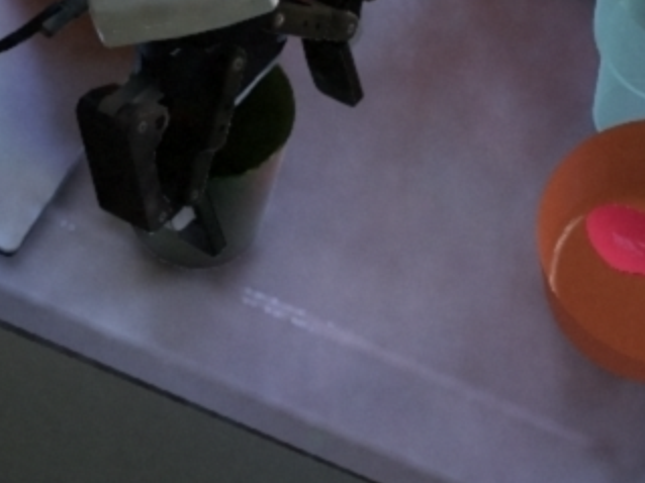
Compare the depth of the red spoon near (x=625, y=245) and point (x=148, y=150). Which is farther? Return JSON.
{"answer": "red spoon near (x=625, y=245)"}
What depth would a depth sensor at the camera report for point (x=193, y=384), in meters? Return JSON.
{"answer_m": 1.21}
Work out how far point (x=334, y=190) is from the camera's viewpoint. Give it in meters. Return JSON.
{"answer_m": 1.26}
